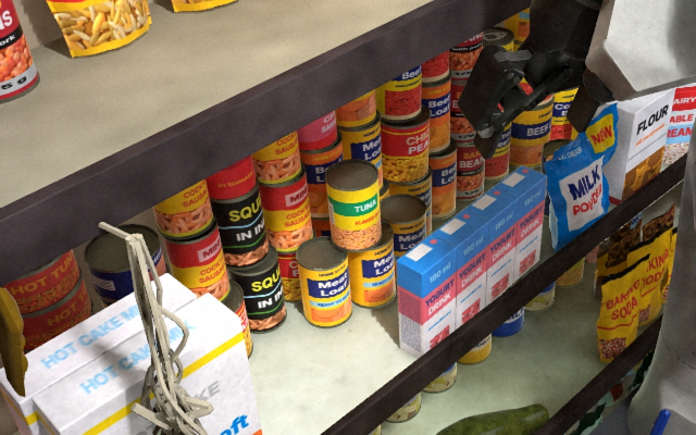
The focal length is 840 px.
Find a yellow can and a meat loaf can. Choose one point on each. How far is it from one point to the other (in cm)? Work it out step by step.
Yellow can: pixel (347, 215), depth ≈ 81.7 cm
Meat loaf can: pixel (334, 283), depth ≈ 84.3 cm
Gap in the image plane ≈ 6.9 cm
Depth gap = 84.3 − 81.7 = 2.6 cm
Total distance = √(gap in the image plane² + depth gap²) = √(6.9² + 2.6²) = 7.4 cm
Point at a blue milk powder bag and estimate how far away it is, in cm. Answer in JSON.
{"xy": [573, 201], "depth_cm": 92.1}
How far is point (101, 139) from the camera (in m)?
0.530
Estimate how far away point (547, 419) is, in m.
1.110
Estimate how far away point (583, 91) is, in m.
0.661
